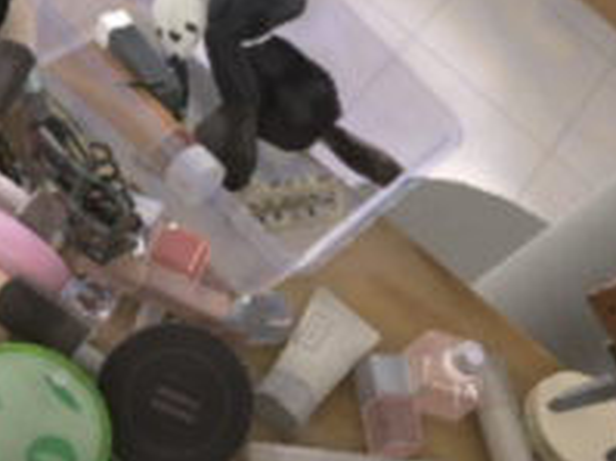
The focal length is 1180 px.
Operator: Tell me the distance from the viewpoint to the dark round compact at (184,388). I need it in cm. Digits only.
Robot: 66.2
Operator: Tell me the distance from the viewpoint to the point at (605,447). I need it in cm. Digits only.
Robot: 80.9
Operator: Tell me the distance from the viewpoint to the point at (280,289). I need it in cm. Digits only.
Robot: 77.8
